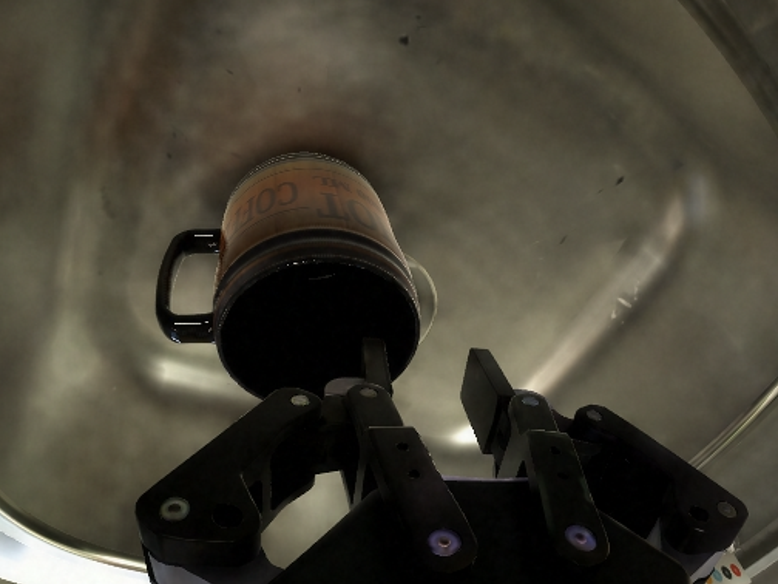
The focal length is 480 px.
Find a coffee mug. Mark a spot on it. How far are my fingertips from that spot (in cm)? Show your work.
Where the fingertips would meet: pixel (422, 367), depth ~ 17.1 cm
Coffee mug: pixel (287, 212), depth ~ 19.3 cm
Ahead = object depth - fingertip depth = 19.3 - 17.1 = 2.2 cm
Right of the fingertips ~ -5.0 cm
Down from the fingertips ~ -6.1 cm
Total distance = sqrt(ahead**2 + right**2 + down**2) = sqrt(2.2**2 + (-5.0)**2 + (-6.1)**2) = 8.2 cm
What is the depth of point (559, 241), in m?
0.298
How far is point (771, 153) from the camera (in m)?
0.121
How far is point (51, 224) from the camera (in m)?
0.211
